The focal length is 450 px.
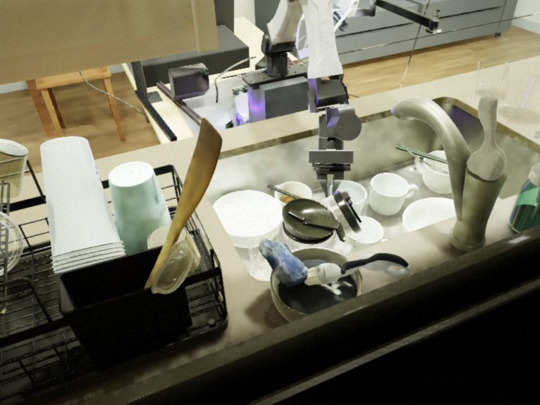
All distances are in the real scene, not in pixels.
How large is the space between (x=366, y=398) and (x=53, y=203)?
1.811 feet

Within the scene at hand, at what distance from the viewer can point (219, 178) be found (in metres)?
1.044

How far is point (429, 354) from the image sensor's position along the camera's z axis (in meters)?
0.704

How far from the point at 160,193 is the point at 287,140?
438mm

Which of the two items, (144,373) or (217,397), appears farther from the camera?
(144,373)

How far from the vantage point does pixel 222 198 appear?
1051mm

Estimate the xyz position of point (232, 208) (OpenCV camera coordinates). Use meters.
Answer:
(-0.089, 0.014, 1.078)

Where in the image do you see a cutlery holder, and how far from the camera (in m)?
(95,291), 0.584 m

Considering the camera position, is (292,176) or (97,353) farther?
(292,176)

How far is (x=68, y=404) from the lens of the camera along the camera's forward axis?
1.801 feet

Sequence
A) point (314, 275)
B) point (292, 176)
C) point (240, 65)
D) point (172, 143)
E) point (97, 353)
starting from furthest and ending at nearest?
1. point (240, 65)
2. point (292, 176)
3. point (172, 143)
4. point (314, 275)
5. point (97, 353)

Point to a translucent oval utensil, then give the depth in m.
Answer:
(169,272), 0.491 m

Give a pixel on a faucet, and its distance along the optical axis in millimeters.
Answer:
(484, 197), 671 millimeters

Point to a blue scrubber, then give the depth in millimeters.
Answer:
(298, 274), 619 millimeters

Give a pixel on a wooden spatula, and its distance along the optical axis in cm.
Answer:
[190, 202], 51.1 cm

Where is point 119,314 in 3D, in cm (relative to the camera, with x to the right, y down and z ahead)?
(-18.1, 13.4, 53.8)

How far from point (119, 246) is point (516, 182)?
916 millimetres

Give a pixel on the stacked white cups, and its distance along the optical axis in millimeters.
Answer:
[80, 202], 627 millimeters

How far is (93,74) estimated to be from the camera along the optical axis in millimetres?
2530

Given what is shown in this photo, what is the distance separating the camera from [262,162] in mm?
1071

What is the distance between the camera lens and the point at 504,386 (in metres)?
0.975

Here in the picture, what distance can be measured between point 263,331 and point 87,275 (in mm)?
245

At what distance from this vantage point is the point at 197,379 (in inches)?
18.51
